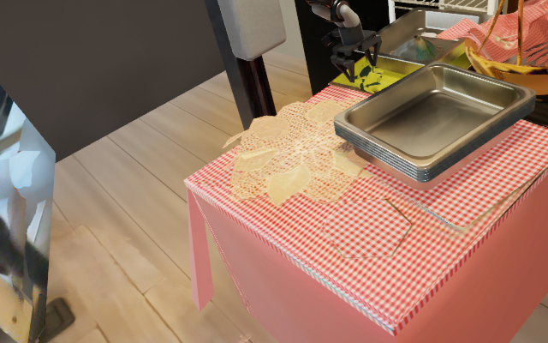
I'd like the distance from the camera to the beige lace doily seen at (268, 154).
around 1097 millimetres

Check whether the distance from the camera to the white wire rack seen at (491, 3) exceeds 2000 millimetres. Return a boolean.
false

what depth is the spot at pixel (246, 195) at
around 994 millimetres

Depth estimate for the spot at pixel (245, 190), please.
around 1007 millimetres

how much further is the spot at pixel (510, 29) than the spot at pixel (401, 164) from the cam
around 330 millimetres

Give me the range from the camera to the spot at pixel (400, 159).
around 838 millimetres

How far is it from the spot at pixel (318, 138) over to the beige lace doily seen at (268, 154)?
around 128 millimetres

